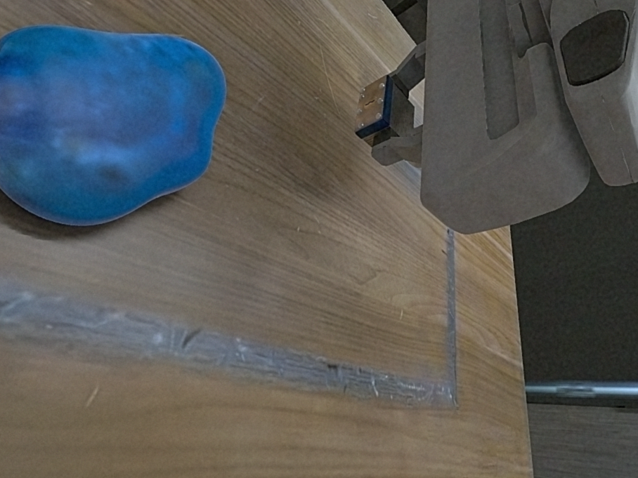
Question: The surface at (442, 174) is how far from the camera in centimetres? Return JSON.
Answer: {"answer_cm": 18.6}

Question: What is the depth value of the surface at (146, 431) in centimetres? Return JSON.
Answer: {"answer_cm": 19.9}

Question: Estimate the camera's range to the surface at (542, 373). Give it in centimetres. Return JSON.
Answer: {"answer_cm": 147.2}

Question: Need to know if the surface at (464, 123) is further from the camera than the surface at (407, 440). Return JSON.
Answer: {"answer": false}

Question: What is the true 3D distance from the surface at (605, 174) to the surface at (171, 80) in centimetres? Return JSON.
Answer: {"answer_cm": 21.6}

